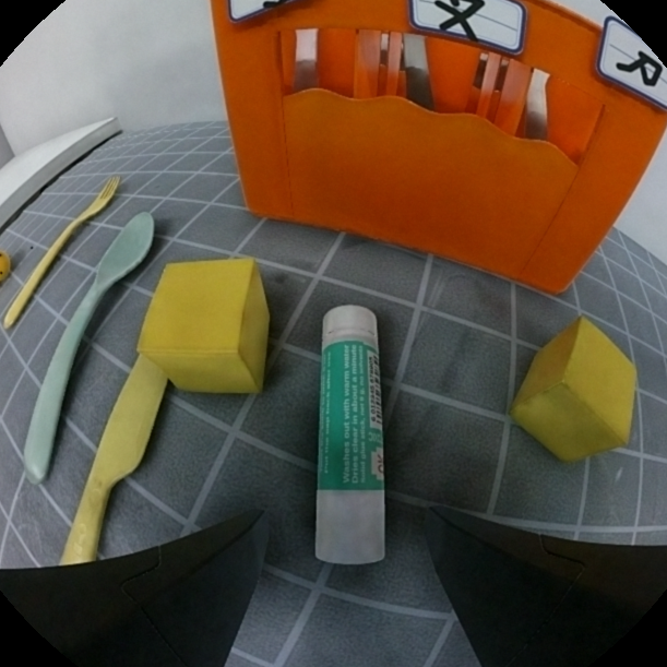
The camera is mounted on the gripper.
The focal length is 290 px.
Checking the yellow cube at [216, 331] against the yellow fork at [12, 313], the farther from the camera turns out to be the yellow fork.
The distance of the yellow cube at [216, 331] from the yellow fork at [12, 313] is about 20.2 cm.
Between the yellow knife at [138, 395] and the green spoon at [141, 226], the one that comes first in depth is the yellow knife.
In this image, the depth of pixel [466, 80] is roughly 10.1 cm.
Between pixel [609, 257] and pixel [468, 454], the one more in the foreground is pixel [468, 454].
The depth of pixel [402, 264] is 13.7 cm.
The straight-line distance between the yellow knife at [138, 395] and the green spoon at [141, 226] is 11.0 cm.
